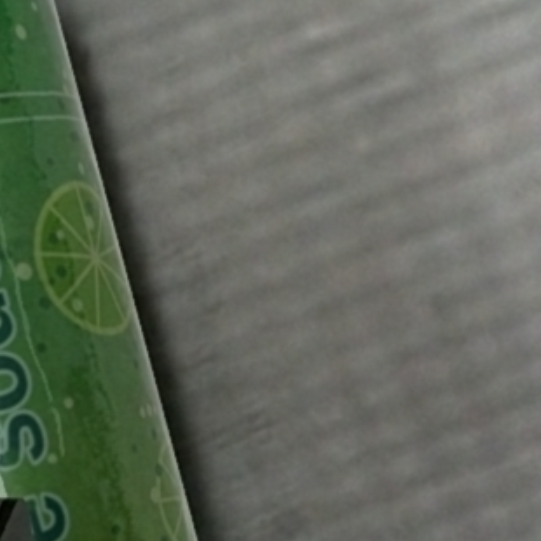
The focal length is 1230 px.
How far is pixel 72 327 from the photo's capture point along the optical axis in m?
0.20

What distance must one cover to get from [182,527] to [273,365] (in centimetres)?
4.5

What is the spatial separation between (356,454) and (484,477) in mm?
26

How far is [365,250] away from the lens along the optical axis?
0.792 feet

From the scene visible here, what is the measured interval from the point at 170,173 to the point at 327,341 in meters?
0.04

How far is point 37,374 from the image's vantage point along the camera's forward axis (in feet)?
0.63

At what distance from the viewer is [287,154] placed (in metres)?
0.24

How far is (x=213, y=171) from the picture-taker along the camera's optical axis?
243mm

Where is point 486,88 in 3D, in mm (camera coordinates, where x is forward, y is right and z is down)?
(239, 42, -35)

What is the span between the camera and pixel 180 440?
0.24 m

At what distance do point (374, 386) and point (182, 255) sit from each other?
4.6 cm

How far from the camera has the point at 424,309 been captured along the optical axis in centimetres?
24.1

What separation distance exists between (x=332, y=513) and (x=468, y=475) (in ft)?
0.09

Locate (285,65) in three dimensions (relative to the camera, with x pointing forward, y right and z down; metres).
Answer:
(0.241, 0.003, -0.040)

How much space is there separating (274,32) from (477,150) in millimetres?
45

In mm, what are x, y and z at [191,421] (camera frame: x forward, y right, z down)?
(245, -16, 30)

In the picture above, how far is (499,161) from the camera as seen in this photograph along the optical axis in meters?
0.24

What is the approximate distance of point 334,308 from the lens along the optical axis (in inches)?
9.53
